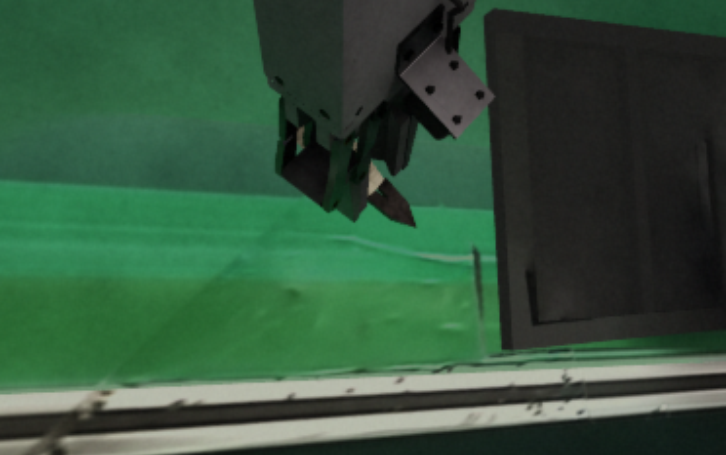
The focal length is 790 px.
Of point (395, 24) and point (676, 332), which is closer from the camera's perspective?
point (395, 24)

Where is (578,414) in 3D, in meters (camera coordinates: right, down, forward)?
(0.142, 0.124, 0.506)

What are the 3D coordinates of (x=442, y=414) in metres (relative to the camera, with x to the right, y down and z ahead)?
(0.048, 0.114, 0.474)

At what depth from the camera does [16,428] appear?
401 millimetres

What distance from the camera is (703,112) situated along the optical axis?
571 millimetres

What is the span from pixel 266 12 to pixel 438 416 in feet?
0.924

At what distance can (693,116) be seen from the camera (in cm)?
56.7

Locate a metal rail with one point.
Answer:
[280,424]

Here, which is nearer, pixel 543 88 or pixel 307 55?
pixel 307 55

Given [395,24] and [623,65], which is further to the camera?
[623,65]

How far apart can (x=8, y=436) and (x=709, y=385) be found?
1.457ft

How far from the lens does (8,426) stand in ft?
1.312

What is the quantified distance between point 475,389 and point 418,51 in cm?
24.5

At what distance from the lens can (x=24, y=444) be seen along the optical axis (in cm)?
40.1

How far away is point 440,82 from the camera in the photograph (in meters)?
0.318

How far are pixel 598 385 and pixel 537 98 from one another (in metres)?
0.198

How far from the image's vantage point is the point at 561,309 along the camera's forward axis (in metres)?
0.508

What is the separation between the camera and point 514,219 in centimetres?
49.2
